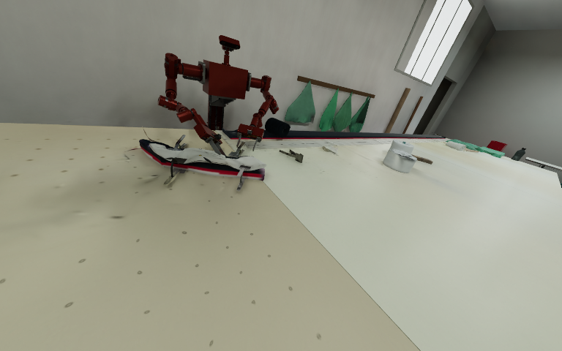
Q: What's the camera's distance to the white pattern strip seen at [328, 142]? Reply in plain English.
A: The white pattern strip seen at [328, 142] lies at roughly 6.0 feet from the camera.
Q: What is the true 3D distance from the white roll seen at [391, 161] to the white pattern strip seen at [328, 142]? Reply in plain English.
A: The vector from the white roll seen at [391, 161] to the white pattern strip seen at [328, 142] has a length of 1.9 feet.
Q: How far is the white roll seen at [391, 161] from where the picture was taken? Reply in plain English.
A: From the viewpoint of this photo, the white roll seen at [391, 161] is 5.0 feet away.
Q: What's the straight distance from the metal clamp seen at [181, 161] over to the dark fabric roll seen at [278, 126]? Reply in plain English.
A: The straight-line distance between the metal clamp seen at [181, 161] and the dark fabric roll seen at [278, 126] is 2.8 feet.
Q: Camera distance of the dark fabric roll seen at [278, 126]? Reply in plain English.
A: The z-distance from the camera to the dark fabric roll seen at [278, 126] is 4.9 feet.
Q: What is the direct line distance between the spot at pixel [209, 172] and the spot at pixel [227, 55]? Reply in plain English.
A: The direct distance between the spot at pixel [209, 172] and the spot at pixel [227, 55] works out to 3.5 feet.
